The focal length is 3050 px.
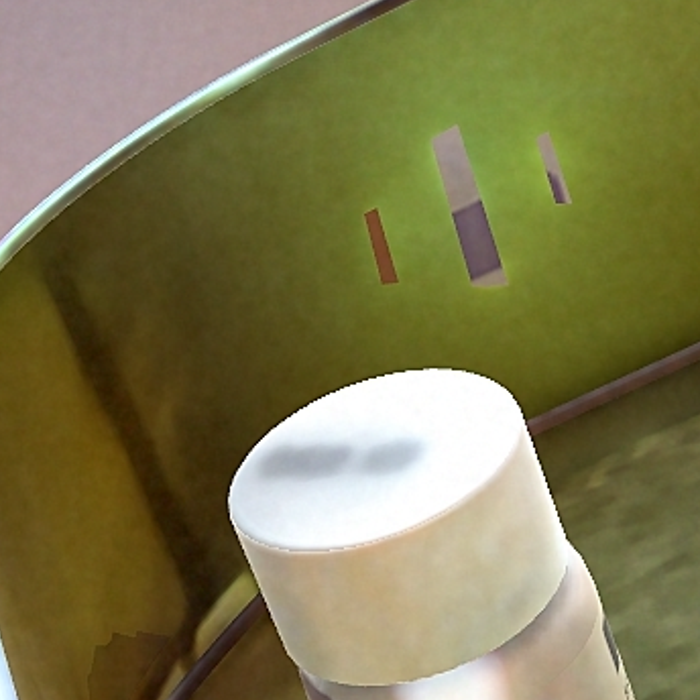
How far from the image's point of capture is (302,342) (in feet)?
1.434

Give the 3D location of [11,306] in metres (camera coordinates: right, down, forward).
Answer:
(-0.044, -0.006, 0.398)

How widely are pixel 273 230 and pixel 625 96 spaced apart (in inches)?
2.20

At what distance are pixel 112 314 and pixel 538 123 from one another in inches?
2.77

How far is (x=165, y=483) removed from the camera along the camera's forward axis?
1.387ft

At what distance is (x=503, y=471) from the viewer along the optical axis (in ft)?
1.091

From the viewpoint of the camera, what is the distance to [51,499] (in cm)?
40.3

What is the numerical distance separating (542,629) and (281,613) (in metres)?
0.029

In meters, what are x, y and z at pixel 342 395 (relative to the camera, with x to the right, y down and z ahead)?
(-0.001, 0.005, 0.355)

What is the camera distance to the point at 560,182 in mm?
443

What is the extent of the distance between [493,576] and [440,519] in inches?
0.41

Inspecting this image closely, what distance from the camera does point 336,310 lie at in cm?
43.8

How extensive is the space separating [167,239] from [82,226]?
15mm

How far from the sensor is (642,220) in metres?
0.449

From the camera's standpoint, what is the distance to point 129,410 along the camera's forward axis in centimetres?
41.7

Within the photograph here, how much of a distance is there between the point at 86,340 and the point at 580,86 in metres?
0.083

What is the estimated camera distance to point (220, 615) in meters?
0.433

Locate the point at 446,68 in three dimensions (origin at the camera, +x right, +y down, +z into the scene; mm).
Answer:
(14, -40, 432)
